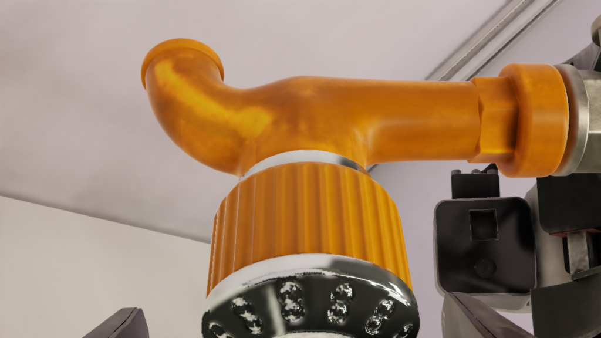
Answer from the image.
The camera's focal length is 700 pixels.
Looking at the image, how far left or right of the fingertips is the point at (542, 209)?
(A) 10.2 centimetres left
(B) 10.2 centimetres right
B
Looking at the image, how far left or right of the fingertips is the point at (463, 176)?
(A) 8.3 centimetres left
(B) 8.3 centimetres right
B
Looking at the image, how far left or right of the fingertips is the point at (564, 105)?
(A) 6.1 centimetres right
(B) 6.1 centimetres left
A
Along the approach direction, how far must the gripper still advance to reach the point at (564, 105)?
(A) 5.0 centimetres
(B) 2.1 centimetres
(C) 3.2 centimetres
C
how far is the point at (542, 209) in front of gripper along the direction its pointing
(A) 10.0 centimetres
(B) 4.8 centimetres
A
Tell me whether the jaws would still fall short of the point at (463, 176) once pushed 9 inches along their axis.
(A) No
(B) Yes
A
